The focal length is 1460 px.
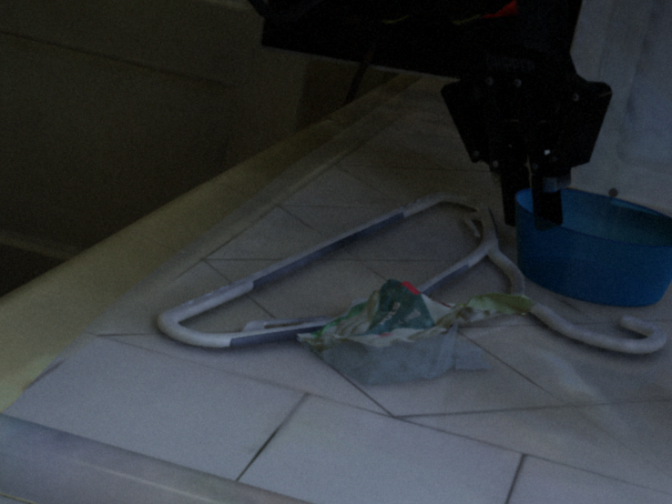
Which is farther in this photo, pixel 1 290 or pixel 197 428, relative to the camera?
pixel 1 290

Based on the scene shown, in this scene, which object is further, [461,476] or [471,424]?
[471,424]

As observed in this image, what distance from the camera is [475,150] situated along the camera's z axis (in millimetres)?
999

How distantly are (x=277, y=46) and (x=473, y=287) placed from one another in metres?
0.623

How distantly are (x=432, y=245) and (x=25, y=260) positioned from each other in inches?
42.03

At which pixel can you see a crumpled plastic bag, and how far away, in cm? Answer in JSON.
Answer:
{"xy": [406, 350], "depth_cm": 71.4}

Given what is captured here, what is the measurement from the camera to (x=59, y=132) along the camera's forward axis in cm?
189.8

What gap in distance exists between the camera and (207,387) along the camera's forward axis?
68.1 centimetres

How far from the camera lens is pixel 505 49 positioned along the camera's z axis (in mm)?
954

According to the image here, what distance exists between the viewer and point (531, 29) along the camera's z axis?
926mm

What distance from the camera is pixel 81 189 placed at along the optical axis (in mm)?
1911

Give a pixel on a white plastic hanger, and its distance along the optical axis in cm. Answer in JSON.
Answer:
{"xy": [168, 324], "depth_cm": 73.0}

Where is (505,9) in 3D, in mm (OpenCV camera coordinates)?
(108, -154, 925)

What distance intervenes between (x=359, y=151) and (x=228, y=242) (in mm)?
327

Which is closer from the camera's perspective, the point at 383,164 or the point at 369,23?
the point at 383,164

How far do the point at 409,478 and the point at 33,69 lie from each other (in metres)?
1.368

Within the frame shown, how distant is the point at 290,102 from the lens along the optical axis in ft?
5.898

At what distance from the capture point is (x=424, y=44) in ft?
4.887

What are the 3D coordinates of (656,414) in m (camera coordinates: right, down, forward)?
(0.167, 0.085, 0.756)

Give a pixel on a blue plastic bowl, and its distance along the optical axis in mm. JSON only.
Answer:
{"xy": [583, 265], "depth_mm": 901}
